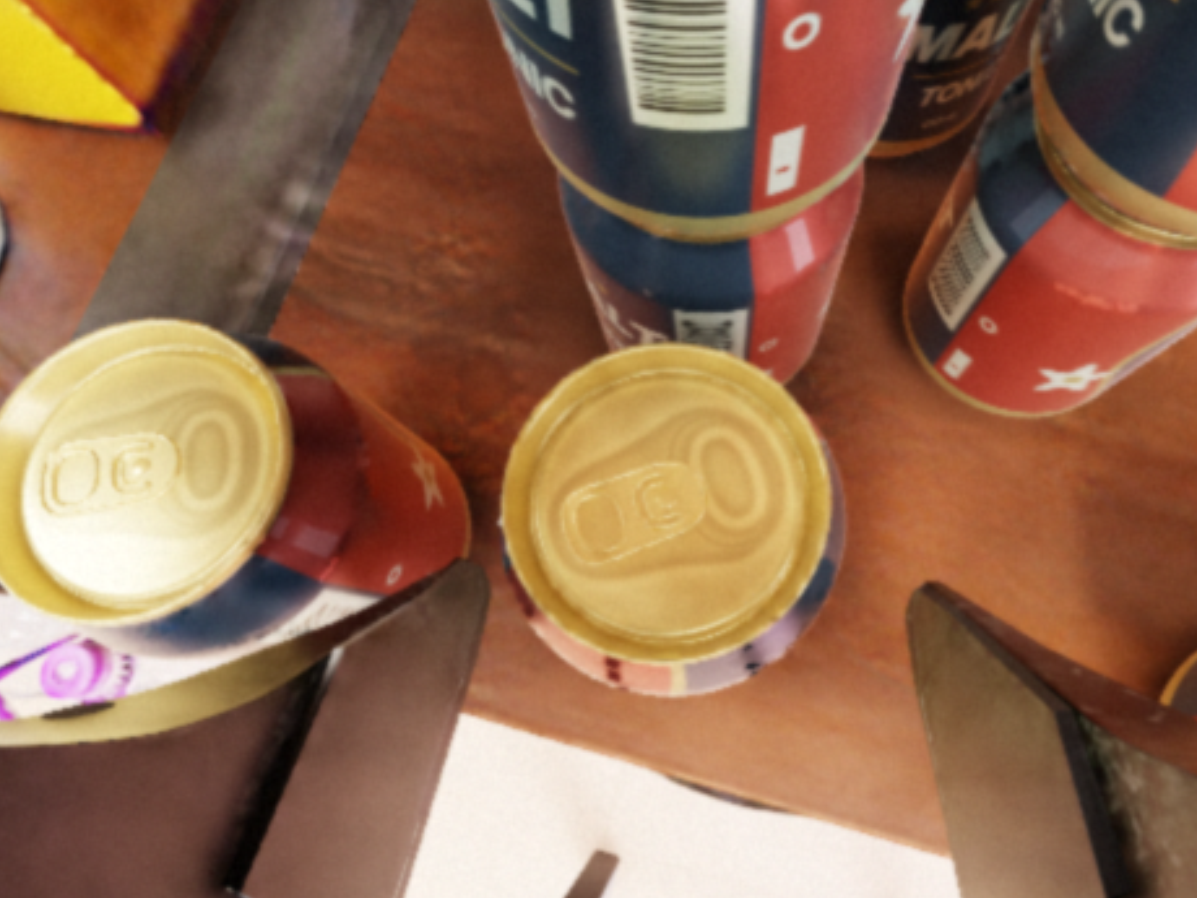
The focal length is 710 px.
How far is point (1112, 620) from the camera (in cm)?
19.7
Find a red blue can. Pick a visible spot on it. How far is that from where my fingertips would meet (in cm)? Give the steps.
Where the fingertips would meet: at (693, 568), depth ≈ 14.1 cm
Red blue can: at (675, 542), depth ≈ 11.8 cm
Ahead = object depth − fingertip depth = 11.8 − 14.1 = -2.3 cm
Right of the fingertips ≈ -0.3 cm
Down from the fingertips ≈ -0.7 cm
Total distance = √(ahead² + right² + down²) = √((-2.3)² + (-0.3)² + (-0.7)²) = 2.4 cm
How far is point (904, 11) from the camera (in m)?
0.092
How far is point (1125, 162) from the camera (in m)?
0.111
